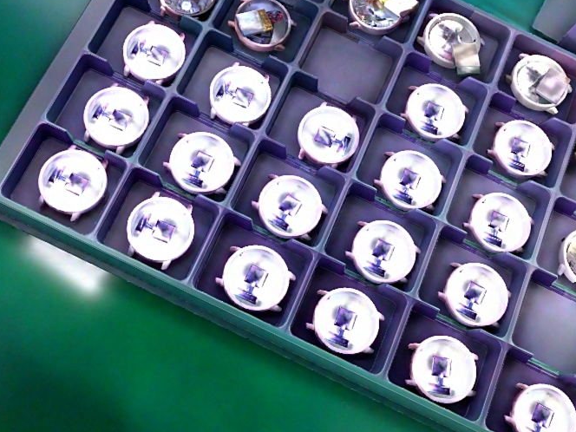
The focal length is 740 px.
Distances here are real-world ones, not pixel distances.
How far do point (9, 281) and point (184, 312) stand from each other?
0.117 metres

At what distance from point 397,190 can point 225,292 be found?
145 mm

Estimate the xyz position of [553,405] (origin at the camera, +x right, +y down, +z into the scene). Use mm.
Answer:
(181, 130, 512)

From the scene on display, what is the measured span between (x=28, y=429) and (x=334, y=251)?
232 mm

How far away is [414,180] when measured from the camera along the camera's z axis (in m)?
0.543

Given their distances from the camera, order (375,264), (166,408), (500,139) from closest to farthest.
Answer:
(166,408), (375,264), (500,139)

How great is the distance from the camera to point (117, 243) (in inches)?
19.69

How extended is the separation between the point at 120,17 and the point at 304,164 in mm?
177

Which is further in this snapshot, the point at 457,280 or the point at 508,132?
the point at 508,132

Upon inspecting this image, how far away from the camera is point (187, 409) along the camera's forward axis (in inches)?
18.90

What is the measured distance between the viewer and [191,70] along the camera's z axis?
537 millimetres

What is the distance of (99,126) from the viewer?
0.518 m

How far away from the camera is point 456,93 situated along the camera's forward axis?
575 mm

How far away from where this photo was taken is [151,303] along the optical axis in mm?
496

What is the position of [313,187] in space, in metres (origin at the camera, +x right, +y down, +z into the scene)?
(0.018, -0.020, 0.523)

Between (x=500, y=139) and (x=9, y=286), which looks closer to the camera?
(x=9, y=286)

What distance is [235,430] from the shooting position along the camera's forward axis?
481mm
